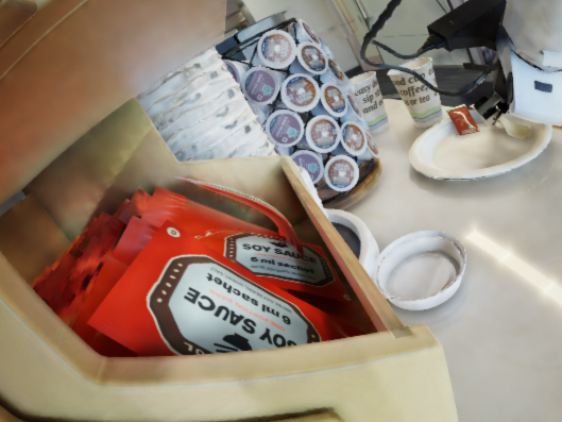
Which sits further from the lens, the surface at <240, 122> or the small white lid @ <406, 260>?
The small white lid @ <406, 260>
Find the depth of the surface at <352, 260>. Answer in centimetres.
Approx. 9.7 cm
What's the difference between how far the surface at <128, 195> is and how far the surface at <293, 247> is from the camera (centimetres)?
Approx. 3.0 cm
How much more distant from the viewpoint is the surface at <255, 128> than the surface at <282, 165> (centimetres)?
Approx. 5.0 cm
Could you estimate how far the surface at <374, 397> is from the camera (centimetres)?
Approx. 6.2 cm
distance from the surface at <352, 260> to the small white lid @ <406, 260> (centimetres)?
Approx. 26.5 cm
